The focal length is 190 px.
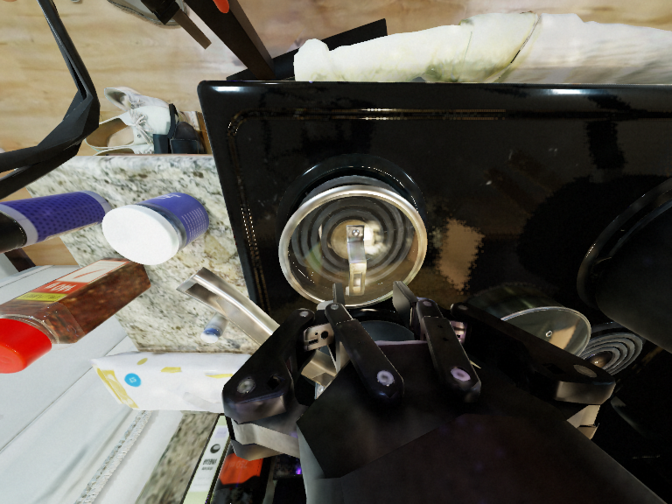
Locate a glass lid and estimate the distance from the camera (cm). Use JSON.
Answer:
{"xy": [339, 233], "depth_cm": 20.8}

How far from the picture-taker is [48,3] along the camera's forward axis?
0.062 m

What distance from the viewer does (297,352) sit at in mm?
114

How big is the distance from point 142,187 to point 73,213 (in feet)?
0.233

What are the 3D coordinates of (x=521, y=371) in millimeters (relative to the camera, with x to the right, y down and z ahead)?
(79, 51, 83)

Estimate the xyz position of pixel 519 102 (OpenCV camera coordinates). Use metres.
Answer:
(0.173, -0.141, 0.183)

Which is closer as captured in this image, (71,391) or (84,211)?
(84,211)

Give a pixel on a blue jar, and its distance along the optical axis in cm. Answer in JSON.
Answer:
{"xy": [197, 222], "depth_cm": 25.1}

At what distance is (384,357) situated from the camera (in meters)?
0.074

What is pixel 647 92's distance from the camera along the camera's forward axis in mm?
184

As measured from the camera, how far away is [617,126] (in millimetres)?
201

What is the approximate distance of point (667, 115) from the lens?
0.196 m

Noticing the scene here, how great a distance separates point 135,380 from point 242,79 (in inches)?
41.33

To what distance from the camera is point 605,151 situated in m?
0.211

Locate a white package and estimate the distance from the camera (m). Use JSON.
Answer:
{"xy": [155, 389], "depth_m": 0.368}

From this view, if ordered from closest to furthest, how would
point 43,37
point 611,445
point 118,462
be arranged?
point 611,445 < point 118,462 < point 43,37

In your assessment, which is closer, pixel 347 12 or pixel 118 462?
pixel 118 462

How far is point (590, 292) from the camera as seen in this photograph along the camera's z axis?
29.8 cm

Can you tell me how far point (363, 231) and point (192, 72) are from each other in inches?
46.86

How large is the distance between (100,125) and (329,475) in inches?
34.62
